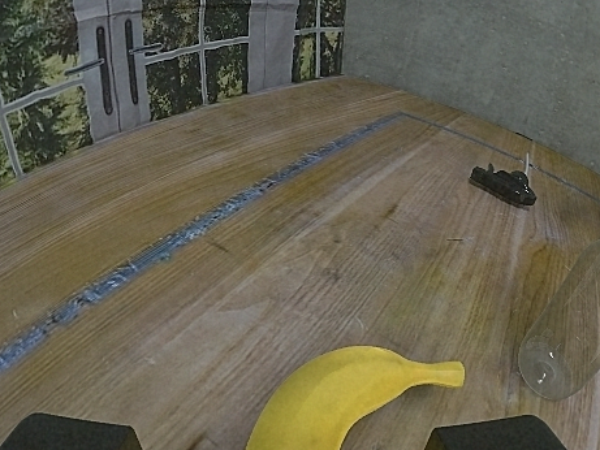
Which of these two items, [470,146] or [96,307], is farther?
[470,146]

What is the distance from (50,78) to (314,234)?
1.224 ft

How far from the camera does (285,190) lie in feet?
1.274

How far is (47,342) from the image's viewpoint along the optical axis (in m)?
0.200

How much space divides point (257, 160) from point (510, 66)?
0.671m

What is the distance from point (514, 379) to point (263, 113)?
52.0cm

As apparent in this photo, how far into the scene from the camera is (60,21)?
34.6 cm

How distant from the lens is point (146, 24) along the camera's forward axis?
45.5 centimetres

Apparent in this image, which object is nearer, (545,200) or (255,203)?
(255,203)

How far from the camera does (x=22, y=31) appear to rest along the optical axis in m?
0.312

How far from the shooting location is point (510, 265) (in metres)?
0.327

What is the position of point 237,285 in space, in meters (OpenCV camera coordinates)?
(-0.045, 0.043, 0.266)

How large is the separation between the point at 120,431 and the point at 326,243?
0.282 m

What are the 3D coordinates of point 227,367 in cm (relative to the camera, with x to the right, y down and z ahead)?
(-4.3, 8.3, 20.7)

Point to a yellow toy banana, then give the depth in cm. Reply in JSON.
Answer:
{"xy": [286, 435], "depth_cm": 12.6}

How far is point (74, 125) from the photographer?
1.412ft

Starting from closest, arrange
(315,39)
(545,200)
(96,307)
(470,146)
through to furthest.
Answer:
(96,307), (545,200), (470,146), (315,39)

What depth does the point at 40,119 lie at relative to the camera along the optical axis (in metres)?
0.380
